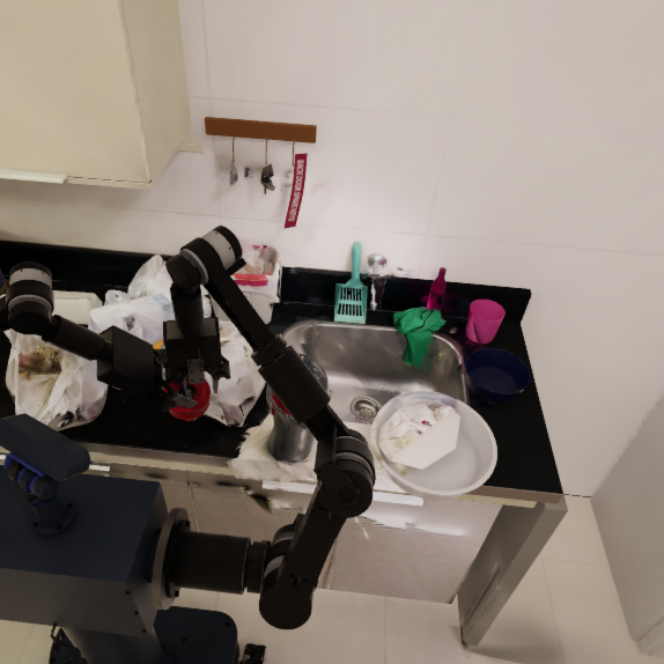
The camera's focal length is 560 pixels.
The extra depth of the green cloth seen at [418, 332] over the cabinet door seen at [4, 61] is 63 cm.
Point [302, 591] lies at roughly 86 cm from the camera.
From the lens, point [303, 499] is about 140 cm away.
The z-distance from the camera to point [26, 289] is 82 cm.
